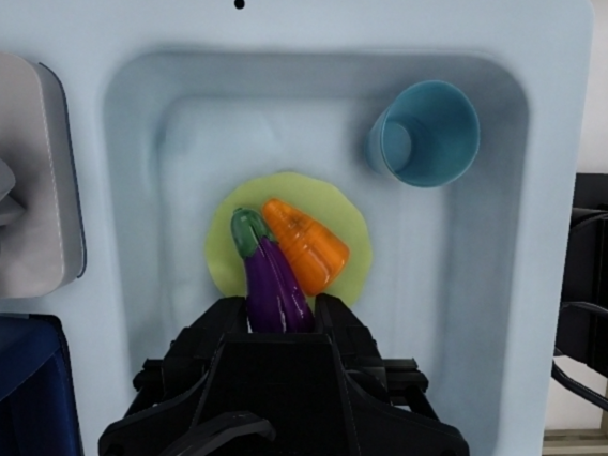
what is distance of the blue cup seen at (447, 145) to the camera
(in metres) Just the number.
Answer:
0.122
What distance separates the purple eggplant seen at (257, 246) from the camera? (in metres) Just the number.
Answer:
0.119
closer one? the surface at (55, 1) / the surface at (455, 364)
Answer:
surface at (55, 1)
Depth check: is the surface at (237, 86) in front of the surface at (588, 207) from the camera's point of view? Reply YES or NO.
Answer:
YES.
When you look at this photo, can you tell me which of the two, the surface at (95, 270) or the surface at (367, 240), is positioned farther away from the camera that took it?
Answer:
surface at (367, 240)
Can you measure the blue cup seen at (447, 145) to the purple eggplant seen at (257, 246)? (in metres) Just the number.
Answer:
0.094
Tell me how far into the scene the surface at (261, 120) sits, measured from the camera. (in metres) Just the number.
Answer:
0.139
